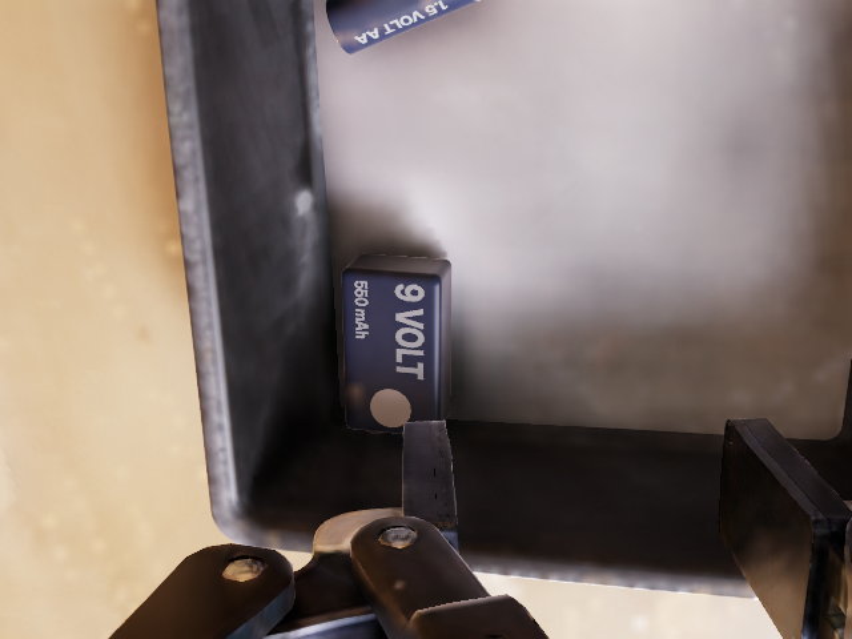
- What translation, sideways and vertical only, points the jaws at the point at column 308, row 179? Reply in plain English.
- That's 5.5 centimeters left and 3.5 centimeters up.
- To point the jaws dead-on at the point at column 302, row 265, how much should they move horizontally and vertically in the tool frame? Reply in plain English.
- About 5.7 centimeters left and 1.2 centimeters up.
- How far to the left or right of where the gripper is pointing is the block battery near column 416, row 333? Reply in plain English.
- Just about 2.7 centimeters left.
